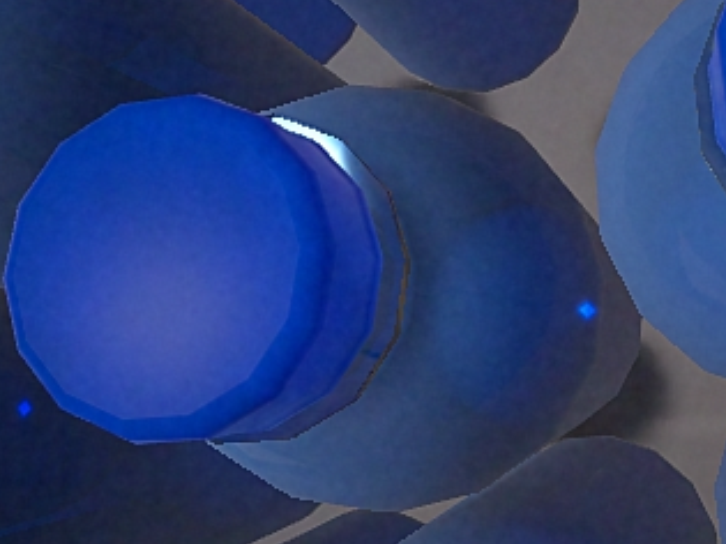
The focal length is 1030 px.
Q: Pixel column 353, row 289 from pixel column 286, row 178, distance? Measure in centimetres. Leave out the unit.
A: 1.2
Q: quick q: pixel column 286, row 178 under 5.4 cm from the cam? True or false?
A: False.
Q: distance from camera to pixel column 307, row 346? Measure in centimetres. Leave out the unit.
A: 8.2
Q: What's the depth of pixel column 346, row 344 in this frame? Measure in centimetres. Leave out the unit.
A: 9.0
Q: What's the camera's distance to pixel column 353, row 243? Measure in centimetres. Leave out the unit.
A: 8.7
